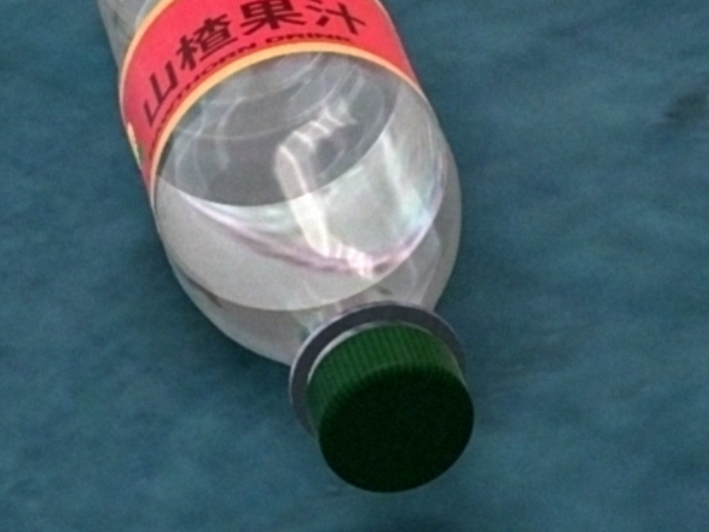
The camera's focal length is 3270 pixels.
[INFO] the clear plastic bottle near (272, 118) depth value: 0.65 m
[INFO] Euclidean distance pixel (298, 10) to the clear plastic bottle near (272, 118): 0.04 m
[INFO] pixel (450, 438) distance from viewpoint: 0.61 m
